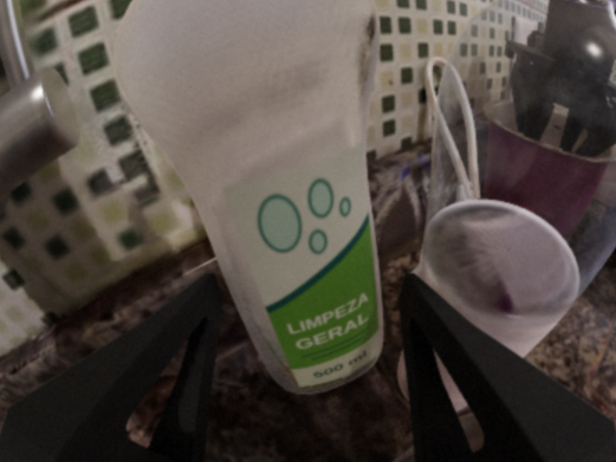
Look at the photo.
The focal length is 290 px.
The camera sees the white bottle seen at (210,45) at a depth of 5 centimeters.
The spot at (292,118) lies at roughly 6 centimeters from the camera.
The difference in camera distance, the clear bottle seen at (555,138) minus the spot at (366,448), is -9 centimeters.
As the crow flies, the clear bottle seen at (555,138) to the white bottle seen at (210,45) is 6 centimeters.
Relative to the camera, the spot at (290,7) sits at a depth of 5 centimeters.
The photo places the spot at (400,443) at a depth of 12 centimeters.
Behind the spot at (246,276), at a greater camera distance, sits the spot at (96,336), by 3 centimeters.
